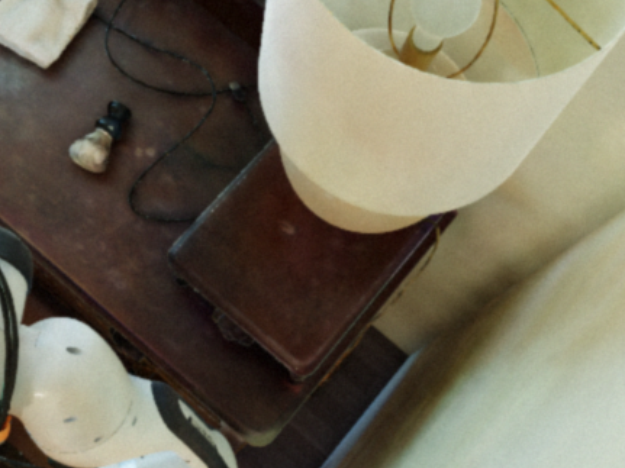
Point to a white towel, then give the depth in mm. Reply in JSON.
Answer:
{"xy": [36, 23], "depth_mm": 1309}

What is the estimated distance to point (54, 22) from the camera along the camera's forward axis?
1.328 meters

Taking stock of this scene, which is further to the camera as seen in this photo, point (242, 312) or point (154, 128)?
point (154, 128)

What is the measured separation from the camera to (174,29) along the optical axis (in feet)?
4.539

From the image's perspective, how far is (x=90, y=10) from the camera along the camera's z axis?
135.7 centimetres

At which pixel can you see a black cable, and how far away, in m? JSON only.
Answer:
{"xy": [239, 93], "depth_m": 1.345}

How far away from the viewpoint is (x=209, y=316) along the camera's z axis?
1257 millimetres

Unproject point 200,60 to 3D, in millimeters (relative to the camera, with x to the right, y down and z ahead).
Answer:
(-171, -266, 1374)

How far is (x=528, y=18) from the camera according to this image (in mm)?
931

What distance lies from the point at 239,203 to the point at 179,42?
1.101ft

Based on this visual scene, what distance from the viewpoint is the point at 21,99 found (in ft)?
4.306

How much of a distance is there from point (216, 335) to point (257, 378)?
0.083 m

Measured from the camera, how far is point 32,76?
4.351 ft

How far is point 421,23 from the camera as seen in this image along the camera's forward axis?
30.77 inches

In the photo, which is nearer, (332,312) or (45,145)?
(332,312)

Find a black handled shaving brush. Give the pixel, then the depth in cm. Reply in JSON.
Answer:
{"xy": [87, 154], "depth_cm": 125.4}

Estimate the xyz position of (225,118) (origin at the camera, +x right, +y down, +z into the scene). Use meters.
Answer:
(-0.131, -0.174, 1.352)

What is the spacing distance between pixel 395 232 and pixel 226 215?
0.225 meters

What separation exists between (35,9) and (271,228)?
495mm

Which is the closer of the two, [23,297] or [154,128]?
[23,297]
